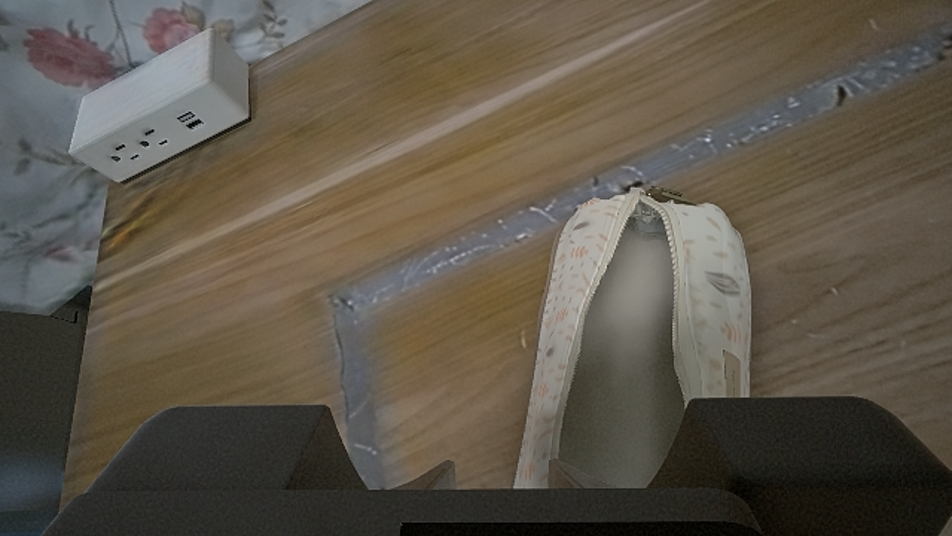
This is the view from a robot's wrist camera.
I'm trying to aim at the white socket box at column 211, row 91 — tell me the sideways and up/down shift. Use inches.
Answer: left 8.6 in, up 2.9 in
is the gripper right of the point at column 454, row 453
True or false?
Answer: true
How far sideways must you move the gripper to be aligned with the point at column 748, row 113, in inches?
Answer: right 5.4 in
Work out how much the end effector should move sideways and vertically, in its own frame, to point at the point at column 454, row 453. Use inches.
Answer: left 0.8 in, down 2.6 in
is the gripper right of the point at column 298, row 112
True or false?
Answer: true
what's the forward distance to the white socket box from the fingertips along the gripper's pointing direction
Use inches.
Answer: 11.2 in
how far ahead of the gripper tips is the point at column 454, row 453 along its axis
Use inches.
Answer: 2.5 in
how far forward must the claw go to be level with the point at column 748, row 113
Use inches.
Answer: 6.7 in
